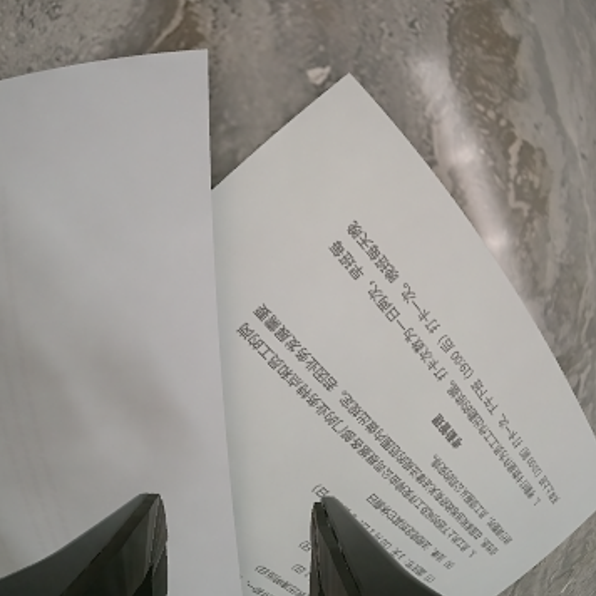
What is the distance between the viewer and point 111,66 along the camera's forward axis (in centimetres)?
9.8

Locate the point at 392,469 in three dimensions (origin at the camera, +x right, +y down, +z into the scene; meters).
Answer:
(0.032, 0.056, 0.135)

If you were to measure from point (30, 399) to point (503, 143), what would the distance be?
0.165 meters

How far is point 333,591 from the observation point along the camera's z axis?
0.162 ft

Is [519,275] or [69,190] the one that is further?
[519,275]

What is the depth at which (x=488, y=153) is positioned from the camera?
0.393 feet

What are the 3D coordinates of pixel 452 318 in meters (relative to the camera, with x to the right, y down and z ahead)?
(0.047, 0.006, 0.126)

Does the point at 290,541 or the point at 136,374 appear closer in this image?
the point at 136,374

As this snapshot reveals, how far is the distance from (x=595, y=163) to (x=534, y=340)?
66mm

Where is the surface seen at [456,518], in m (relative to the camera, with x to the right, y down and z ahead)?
(0.060, 0.082, 0.143)

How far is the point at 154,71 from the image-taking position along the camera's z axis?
100 millimetres

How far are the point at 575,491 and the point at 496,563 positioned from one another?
46 mm

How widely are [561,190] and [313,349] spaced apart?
0.320 feet

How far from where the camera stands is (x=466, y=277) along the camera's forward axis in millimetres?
124

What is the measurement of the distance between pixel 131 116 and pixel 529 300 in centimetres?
13.3

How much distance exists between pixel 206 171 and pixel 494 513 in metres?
0.159

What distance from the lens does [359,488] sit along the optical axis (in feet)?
0.441

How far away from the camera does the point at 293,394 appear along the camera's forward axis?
125 mm

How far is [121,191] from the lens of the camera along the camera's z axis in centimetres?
10.6

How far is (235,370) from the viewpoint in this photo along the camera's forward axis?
0.121 meters

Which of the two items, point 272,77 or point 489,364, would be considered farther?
point 489,364
